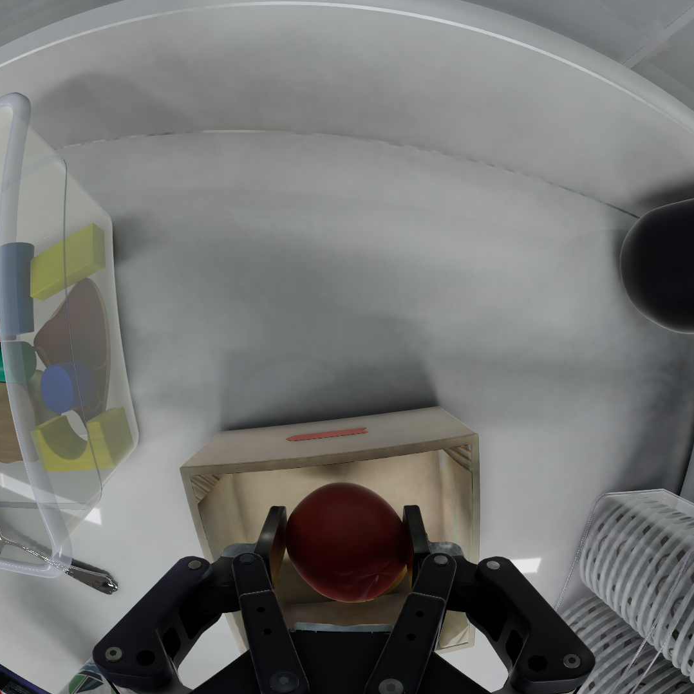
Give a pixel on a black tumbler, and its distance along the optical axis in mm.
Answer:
(693, 290), 143 mm

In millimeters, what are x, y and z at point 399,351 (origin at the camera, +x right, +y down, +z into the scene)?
(30, 3, 213)

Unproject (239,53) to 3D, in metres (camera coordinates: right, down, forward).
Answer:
(-0.049, -0.133, 0.130)

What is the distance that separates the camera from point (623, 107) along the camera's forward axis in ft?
0.375

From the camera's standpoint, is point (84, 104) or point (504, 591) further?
point (84, 104)

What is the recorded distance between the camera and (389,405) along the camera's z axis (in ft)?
0.703

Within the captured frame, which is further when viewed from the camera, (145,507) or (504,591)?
(145,507)

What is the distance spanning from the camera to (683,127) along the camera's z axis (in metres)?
0.105

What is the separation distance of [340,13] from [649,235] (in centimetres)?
20.4

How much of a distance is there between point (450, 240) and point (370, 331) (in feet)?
0.240

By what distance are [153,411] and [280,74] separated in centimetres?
20.2

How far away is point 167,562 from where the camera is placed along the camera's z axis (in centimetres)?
21.3

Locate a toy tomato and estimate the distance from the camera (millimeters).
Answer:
(349, 553), 126 millimeters

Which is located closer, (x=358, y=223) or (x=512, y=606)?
(x=512, y=606)

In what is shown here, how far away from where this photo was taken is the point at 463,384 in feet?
0.706

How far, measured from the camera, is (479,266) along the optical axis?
0.213 metres

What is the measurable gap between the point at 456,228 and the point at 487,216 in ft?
0.077

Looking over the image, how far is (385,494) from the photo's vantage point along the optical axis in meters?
0.210

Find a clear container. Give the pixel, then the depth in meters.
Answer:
(660,577), 0.134 meters

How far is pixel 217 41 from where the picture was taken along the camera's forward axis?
0.394ft
